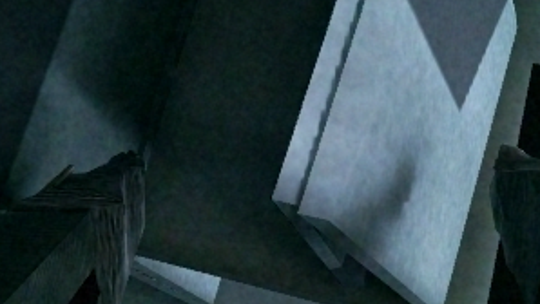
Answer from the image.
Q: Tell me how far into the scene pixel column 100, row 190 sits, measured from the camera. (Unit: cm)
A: 12.5 cm, roughly.
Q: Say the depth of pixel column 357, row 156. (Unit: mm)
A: That's 119 mm.
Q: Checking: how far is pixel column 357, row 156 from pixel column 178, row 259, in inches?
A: Looks like 3.1 in.
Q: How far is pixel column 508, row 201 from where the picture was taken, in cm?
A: It's about 13.5 cm away.
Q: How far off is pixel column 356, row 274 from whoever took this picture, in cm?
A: About 17.0 cm from the camera.
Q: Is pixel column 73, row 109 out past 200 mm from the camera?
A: Nope.
